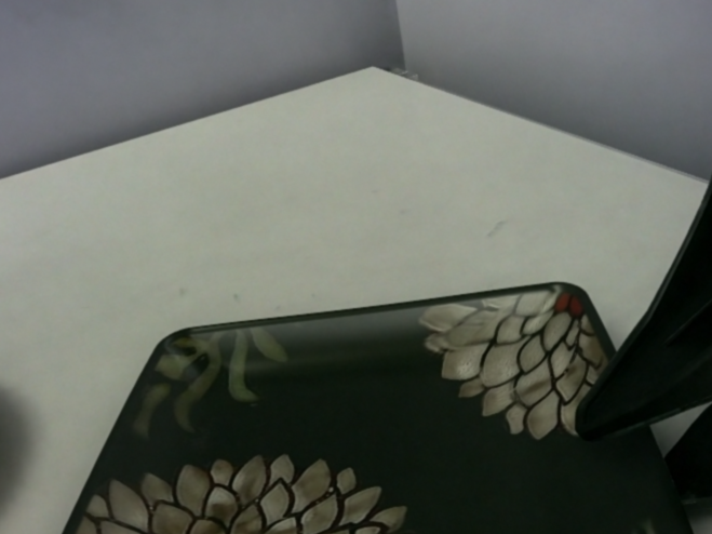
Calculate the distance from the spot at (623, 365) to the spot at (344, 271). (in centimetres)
About 21.3 centimetres
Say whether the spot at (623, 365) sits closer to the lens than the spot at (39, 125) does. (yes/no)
Yes
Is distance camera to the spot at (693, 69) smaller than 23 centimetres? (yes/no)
No
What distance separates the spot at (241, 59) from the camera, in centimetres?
About 73.2 centimetres
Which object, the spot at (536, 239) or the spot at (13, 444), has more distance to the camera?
The spot at (536, 239)
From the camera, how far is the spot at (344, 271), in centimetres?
About 42.9 centimetres
